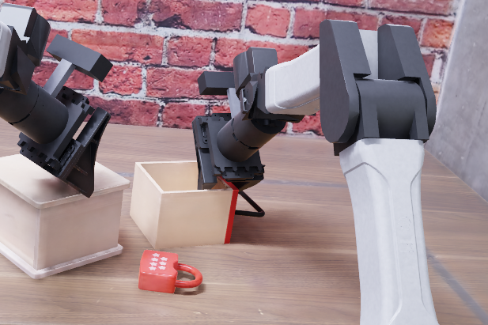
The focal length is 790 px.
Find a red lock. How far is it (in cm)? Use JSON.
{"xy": [159, 276], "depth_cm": 101.6}
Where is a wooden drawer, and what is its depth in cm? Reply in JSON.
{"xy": [166, 198], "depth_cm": 110.4}
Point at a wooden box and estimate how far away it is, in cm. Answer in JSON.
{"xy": [18, 224], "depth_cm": 102.9}
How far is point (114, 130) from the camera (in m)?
1.57
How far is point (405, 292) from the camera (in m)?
0.68
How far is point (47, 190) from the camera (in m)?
1.00
